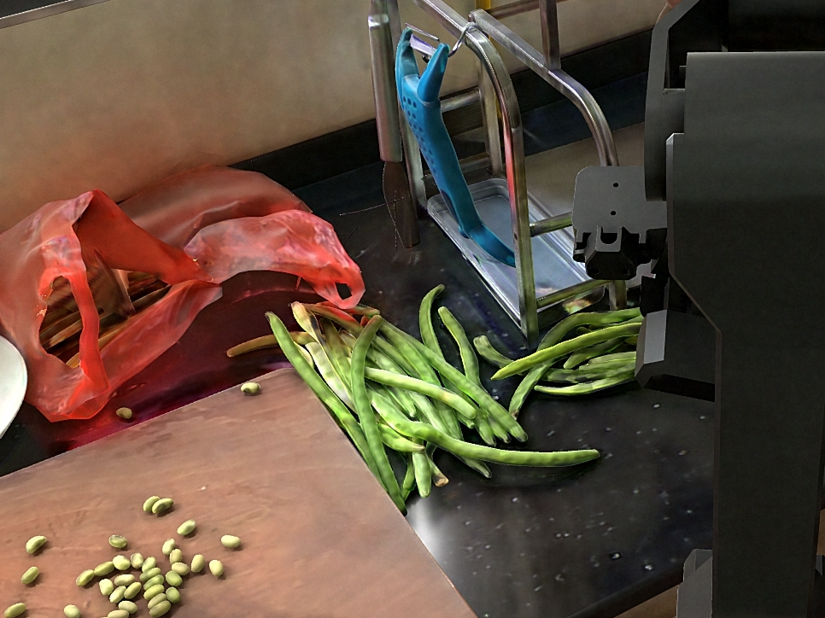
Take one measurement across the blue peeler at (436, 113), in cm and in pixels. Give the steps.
Physical size ≈ 16.0 cm
Opposite edges: (408, 23), (478, 245)
Apparent size = sqrt((478 - 408)^2 + (245 - 23)^2) = 233 px
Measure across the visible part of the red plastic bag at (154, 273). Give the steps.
Physical size ≈ 23.4 cm
Opposite edges: (4, 337), (310, 209)
Apparent size = sqrt((310 - 4)^2 + (337 - 209)^2) = 332 px
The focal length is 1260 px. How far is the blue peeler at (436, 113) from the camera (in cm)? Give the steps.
Distance from the camera = focal length * physical size / apparent size = 1260 * 16.0 / 233 = 86.5 cm
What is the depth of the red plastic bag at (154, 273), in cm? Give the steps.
Distance from the camera = focal length * physical size / apparent size = 1260 * 23.4 / 332 = 88.8 cm
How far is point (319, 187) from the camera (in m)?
1.123
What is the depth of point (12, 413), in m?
0.836
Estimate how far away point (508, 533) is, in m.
0.775
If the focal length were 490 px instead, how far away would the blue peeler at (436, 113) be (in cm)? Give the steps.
Distance from the camera = focal length * physical size / apparent size = 490 * 16.0 / 233 = 33.6 cm
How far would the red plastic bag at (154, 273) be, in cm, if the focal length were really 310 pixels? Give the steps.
Distance from the camera = focal length * physical size / apparent size = 310 * 23.4 / 332 = 21.8 cm
